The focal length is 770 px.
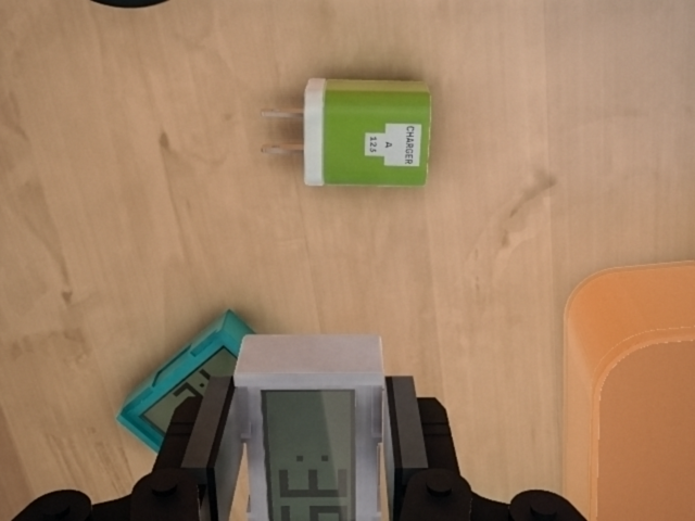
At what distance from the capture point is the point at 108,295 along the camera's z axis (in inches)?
12.18

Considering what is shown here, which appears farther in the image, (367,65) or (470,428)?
(470,428)

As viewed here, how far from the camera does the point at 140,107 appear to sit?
0.279m

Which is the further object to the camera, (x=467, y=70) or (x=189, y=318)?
(x=189, y=318)

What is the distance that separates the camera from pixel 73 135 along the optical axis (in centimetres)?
28.3

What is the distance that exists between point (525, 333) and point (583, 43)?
115 millimetres

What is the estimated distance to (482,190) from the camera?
0.949ft

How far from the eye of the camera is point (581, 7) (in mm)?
263

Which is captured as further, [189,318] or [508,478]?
[508,478]

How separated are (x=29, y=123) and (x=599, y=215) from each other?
214 millimetres

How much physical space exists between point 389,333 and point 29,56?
17.0cm

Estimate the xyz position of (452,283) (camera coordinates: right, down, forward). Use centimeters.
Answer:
(4.1, 0.9, 30.5)

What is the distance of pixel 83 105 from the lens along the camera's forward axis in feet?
0.914

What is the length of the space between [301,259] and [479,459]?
12.2 centimetres

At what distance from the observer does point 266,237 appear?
0.298 meters

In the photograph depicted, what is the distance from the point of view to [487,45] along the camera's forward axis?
0.268m

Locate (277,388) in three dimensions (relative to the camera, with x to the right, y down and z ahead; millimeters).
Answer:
(-16, 29, 176)
